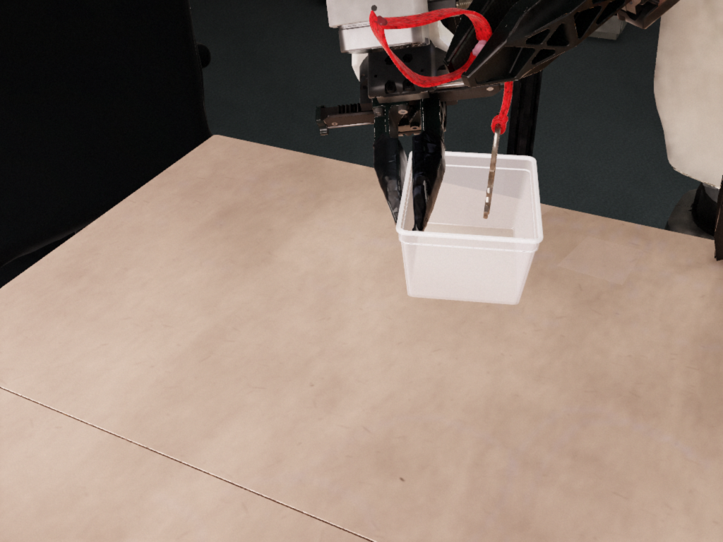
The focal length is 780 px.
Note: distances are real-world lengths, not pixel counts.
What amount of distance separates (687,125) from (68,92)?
0.70m

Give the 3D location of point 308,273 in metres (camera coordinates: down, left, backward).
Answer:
(0.002, 0.042, -0.618)

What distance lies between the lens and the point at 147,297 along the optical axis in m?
0.60

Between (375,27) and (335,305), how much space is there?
33.7 cm

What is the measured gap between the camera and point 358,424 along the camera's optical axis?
0.49 m

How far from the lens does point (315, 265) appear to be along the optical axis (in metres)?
0.63

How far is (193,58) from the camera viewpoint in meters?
1.06

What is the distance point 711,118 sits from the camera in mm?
650

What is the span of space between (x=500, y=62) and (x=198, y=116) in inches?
34.18

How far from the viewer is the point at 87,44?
3.074ft

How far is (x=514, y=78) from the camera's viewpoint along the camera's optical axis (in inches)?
11.64

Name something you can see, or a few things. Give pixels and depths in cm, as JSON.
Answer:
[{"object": "red keychain", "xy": [409, 22], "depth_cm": 27.0}]

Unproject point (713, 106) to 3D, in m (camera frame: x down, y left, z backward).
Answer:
(-0.135, -0.290, -0.642)

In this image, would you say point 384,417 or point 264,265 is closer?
point 384,417

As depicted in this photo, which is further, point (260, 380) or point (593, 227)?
point (593, 227)

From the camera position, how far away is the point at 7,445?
47.9cm

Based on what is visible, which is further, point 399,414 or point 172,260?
point 172,260

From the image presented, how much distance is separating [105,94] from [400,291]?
1.882ft
